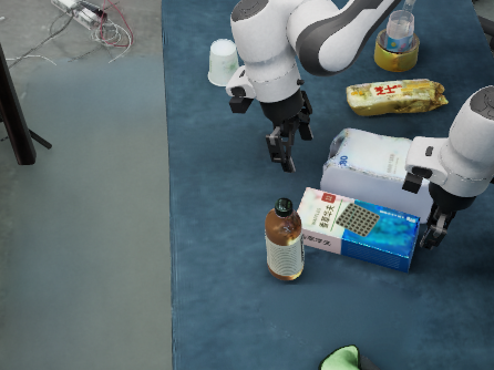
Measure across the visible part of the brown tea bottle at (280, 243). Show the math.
Actual size ≈ 6.4 cm
Edges: (265, 245), (303, 242)
Size in the image = sqrt((303 - 265)^2 + (245 - 242)^2) = 38 px
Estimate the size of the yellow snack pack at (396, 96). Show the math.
Actual size ≈ 19.6 cm
Edges: (346, 100), (441, 94)
Size in the image = sqrt((441 - 346)^2 + (100 - 94)^2) = 95 px
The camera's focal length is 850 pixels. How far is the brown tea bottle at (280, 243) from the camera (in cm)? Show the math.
Depth = focal length * actual size / size in the image = 850 * 6.4 / 38 = 143.2 cm
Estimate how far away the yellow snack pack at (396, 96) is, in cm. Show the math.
Depth = focal length * actual size / size in the image = 850 * 19.6 / 95 = 175.4 cm
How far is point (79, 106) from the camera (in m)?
2.949
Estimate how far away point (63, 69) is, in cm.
308.4
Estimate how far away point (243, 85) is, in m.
1.494
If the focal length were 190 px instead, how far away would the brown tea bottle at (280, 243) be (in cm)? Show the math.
Depth = focal length * actual size / size in the image = 190 * 6.4 / 38 = 32.0 cm
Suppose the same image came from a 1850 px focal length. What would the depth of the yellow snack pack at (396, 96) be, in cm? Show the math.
Depth = focal length * actual size / size in the image = 1850 * 19.6 / 95 = 381.7 cm
